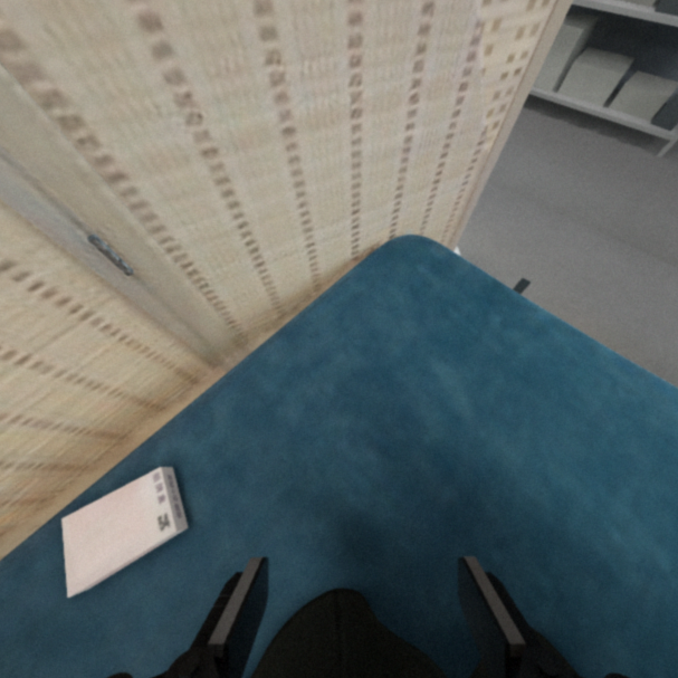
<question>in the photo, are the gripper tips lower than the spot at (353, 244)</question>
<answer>Yes</answer>
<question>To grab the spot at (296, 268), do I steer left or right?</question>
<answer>Left</answer>
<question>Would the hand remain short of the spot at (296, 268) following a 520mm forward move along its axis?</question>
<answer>No</answer>
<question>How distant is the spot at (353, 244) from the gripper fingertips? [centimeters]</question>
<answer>About 34.8cm</answer>
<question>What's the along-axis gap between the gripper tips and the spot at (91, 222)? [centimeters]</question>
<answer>About 6.8cm</answer>
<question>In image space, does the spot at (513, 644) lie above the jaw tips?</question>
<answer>No</answer>
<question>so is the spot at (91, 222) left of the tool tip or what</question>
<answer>Yes</answer>
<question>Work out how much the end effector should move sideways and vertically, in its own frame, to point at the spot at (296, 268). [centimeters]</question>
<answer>Left: 8.1cm; up: 21.0cm</answer>
